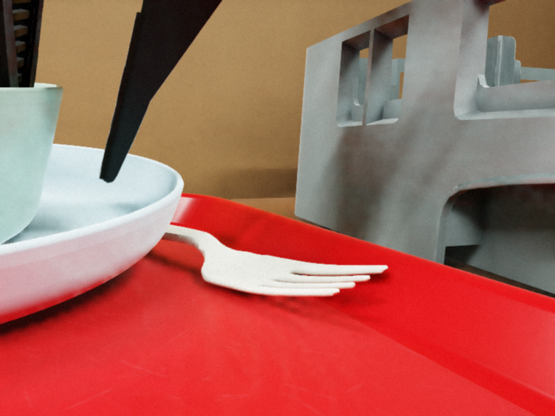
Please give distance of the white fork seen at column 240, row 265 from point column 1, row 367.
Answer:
Around 0.078 metres
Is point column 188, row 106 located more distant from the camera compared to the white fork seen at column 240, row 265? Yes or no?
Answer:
Yes
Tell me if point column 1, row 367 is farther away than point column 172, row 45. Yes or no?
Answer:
No
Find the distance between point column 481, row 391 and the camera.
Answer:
Around 0.094 metres
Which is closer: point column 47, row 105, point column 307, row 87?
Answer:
Point column 47, row 105
